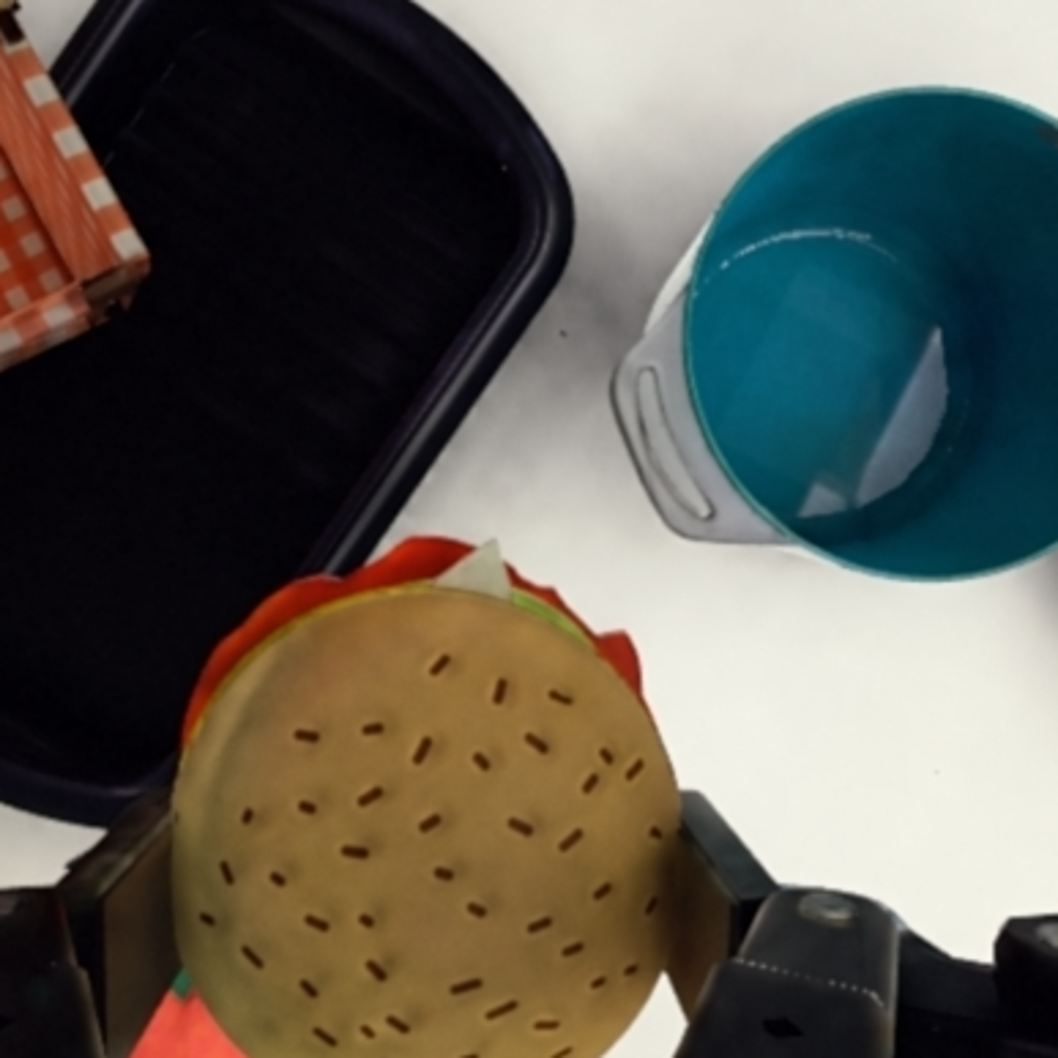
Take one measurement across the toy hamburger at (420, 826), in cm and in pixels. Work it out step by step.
Real size ≈ 6.1 cm
Edges: (172, 826), (680, 826)
Size in pixels = 680 - 172 = 508 px
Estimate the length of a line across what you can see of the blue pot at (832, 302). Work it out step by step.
Real size ≈ 11.9 cm
Edges: (885, 579), (980, 90)
Size in pixels = √((980 - 885)² + (579 - 90)²) = 498 px
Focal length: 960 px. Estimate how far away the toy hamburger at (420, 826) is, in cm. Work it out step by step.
Depth = focal length · real size / size in pixels = 960 · 6.1 / 508 = 11.5 cm
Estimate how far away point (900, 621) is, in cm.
30.2
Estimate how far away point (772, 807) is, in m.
0.302
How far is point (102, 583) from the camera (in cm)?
29.9
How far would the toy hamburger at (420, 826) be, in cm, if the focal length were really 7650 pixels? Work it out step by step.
Depth = focal length · real size / size in pixels = 7650 · 6.1 / 508 = 91.9 cm
